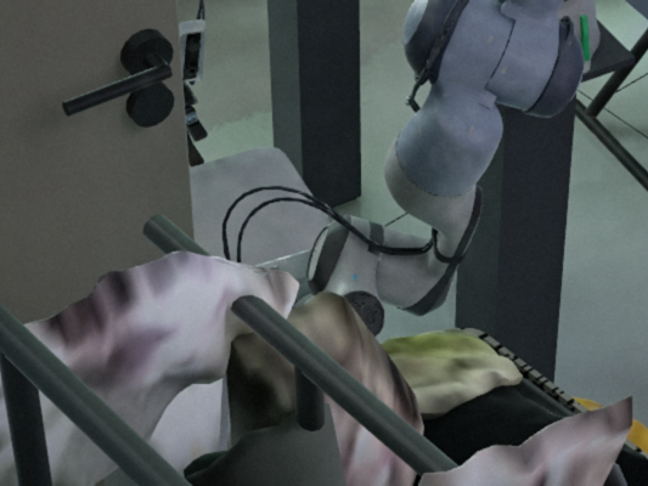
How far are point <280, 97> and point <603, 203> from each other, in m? They're about 0.59 metres apart.
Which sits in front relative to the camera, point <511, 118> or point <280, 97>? point <511, 118>
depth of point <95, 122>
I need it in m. About 2.69 metres.
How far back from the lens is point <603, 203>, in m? The camera is 3.88 metres from point <603, 203>.
